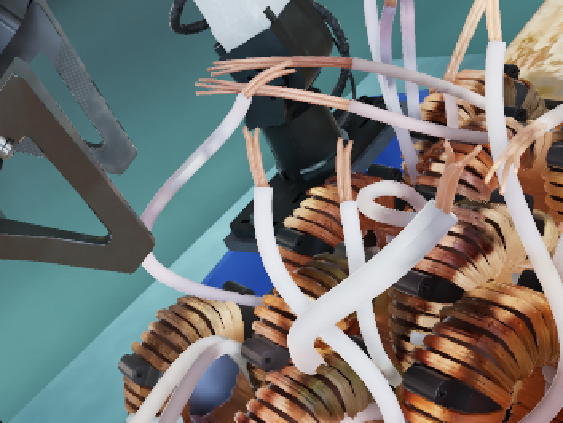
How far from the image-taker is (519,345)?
1.252ft

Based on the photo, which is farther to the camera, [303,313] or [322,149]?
[322,149]

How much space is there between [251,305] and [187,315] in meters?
0.040

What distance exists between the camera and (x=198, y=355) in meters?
0.464

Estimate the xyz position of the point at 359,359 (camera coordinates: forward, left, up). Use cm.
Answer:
(37.2, -3.2, -6.1)

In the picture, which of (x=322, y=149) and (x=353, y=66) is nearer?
(x=353, y=66)

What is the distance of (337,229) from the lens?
0.527 metres

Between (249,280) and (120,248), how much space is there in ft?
4.052

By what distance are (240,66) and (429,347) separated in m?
0.190

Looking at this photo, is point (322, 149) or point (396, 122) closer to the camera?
point (396, 122)

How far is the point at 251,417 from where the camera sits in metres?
0.417

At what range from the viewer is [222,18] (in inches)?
28.63

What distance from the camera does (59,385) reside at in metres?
2.218

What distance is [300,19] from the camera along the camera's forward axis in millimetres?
741

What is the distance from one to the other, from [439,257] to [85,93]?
0.191 meters

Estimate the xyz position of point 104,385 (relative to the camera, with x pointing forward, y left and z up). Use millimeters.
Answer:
(2128, 425, -418)

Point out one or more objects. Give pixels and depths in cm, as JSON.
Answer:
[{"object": "toroid", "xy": [378, 45], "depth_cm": 54.4}]

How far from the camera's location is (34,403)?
2.205 m
